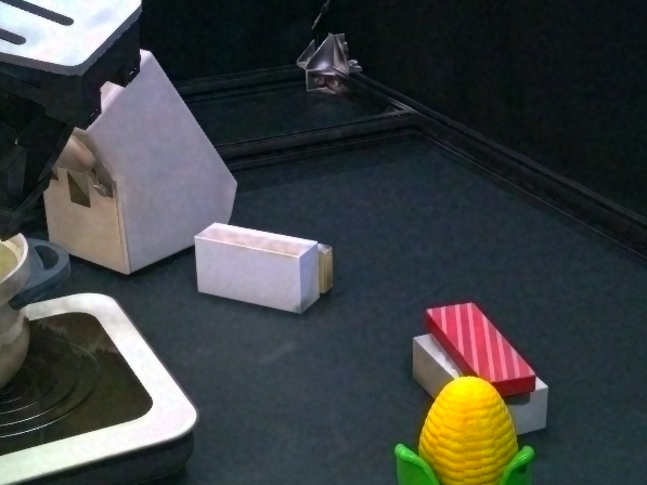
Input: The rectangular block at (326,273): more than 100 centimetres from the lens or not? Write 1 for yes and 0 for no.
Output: 0
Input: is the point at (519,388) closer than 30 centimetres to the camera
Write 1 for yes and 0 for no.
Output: 0
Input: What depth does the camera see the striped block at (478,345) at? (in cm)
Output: Maybe 55 centimetres.
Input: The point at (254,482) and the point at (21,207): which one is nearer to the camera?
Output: The point at (21,207).
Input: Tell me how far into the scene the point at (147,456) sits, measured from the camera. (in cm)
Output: It's about 49 centimetres away.
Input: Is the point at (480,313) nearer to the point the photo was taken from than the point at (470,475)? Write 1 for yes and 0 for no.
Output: 0
